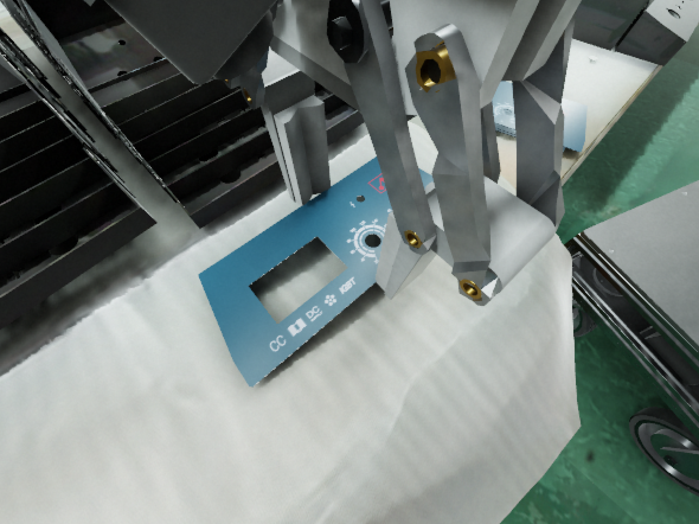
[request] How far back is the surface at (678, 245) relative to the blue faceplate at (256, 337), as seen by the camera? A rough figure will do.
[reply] Close to 0.46m.
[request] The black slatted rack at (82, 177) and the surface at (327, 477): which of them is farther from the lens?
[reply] Looks like the black slatted rack at (82, 177).
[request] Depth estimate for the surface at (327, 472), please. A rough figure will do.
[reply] The surface at (327, 472) sits about 0.11m away.
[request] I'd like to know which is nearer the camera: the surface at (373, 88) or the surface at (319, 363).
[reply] The surface at (373, 88) is closer.
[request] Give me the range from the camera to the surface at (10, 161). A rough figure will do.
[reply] 0.16m.
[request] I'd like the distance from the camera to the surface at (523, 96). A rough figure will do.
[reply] Around 0.06m.
